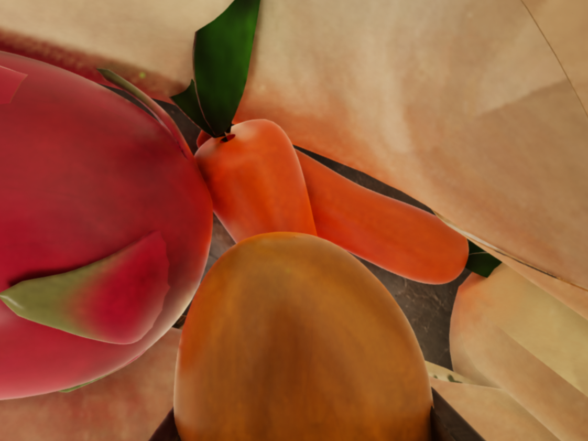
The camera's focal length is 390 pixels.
Operator: Give the depth of the orange carrot at (254, 183) relative to the camera.
Options: 72 millimeters | 27 millimeters | 116 millimeters | 44 millimeters
Robot: 116 millimeters
Operator: Give the depth of the point at (11, 427) relative to the camera.
Options: 117 millimeters | 241 millimeters
Robot: 117 millimeters
Operator: Under 50 millimeters from the camera, the point at (395, 330)?
Options: No | Yes
Robot: No
Operator: the point at (446, 168) further from lens than the point at (515, 85)
Options: Yes | No
Robot: Yes
Operator: What distance separates the point at (453, 356) from the camera?
Options: 881 millimeters | 197 millimeters | 417 millimeters | 93 millimeters
Robot: 197 millimeters
Operator: Ranking the point at (409, 207) and the point at (225, 109) by distance from the camera, which comes out farther?
Options: the point at (409, 207) | the point at (225, 109)
Robot: the point at (409, 207)
Operator: How far apart are the orange carrot at (254, 183) and the point at (395, 330) in real space, point to point?
Options: 30 millimeters | 60 millimeters
Robot: 60 millimeters
Operator: How far is it from the point at (409, 207) over to the point at (11, 427)?
Options: 109 millimeters | 355 millimeters | 240 millimeters | 162 millimeters
Robot: 162 millimeters
